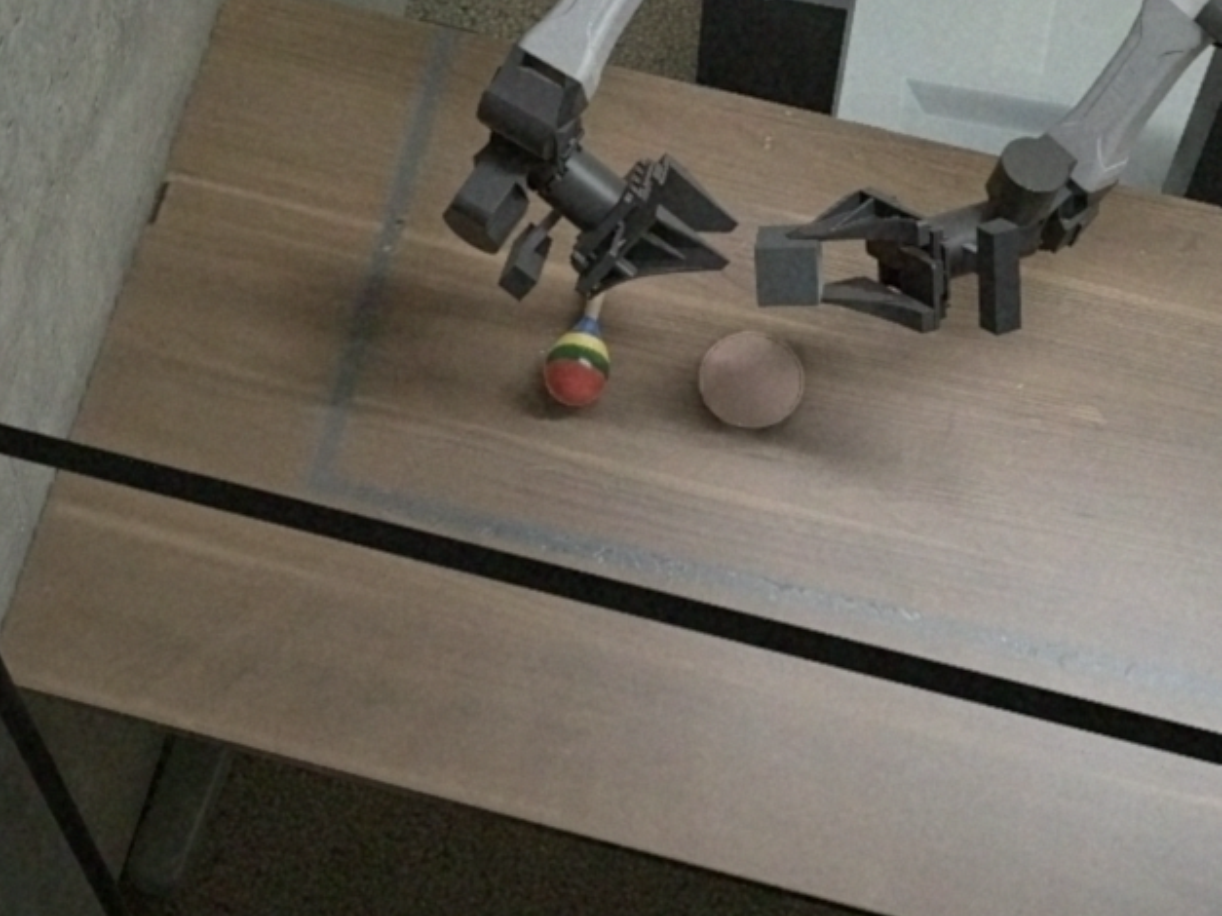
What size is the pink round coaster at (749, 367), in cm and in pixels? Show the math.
True size ~ 9.4 cm
Edge pixels: (715, 344), (787, 416)
Size in pixels = sqrt((787 - 715)**2 + (416 - 344)**2) = 102 px
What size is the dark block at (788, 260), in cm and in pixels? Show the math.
True size ~ 7.1 cm
Edge pixels: (787, 224), (790, 305)
Size in pixels = sqrt((790 - 787)**2 + (305 - 224)**2) = 81 px
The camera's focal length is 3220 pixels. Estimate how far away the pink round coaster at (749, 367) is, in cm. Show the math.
Distance = focal length * true size / size in pixels = 3220 * 9.4 / 102 = 296.7 cm
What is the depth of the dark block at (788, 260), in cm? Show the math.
Distance = focal length * true size / size in pixels = 3220 * 7.1 / 81 = 282.2 cm
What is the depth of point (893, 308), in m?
2.69
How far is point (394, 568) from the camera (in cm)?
284.5
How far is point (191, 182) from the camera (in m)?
3.00
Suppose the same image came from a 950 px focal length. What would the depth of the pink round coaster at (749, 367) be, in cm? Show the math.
Distance = focal length * true size / size in pixels = 950 * 9.4 / 102 = 87.5 cm
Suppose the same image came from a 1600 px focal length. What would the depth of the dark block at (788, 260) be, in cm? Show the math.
Distance = focal length * true size / size in pixels = 1600 * 7.1 / 81 = 140.2 cm
